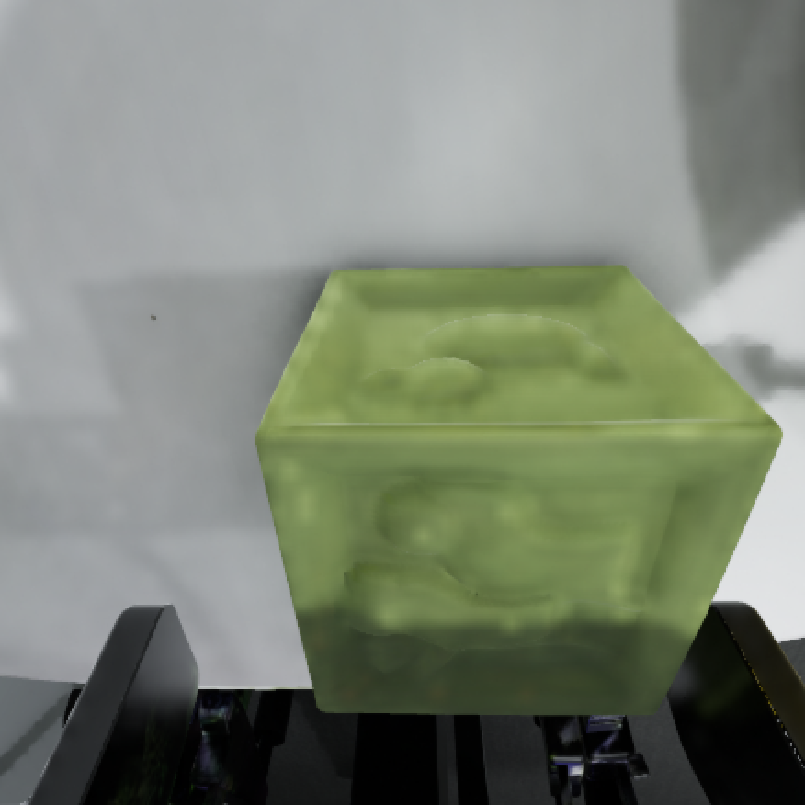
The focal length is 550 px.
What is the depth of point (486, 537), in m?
0.065
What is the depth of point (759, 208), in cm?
9.0
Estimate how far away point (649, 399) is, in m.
0.066
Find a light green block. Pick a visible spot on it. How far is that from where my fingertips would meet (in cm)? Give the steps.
Where the fingertips would meet: pixel (433, 591), depth ~ 9.5 cm
Light green block: pixel (500, 425), depth ~ 5.7 cm
Forward = object depth - fingertip depth = 5.7 - 9.5 = -3.8 cm
Right of the fingertips ~ 0.4 cm
Down from the fingertips ~ -2.5 cm
Distance = sqrt(forward**2 + right**2 + down**2) = sqrt((-3.8)**2 + 0.4**2 + (-2.5)**2) = 4.6 cm
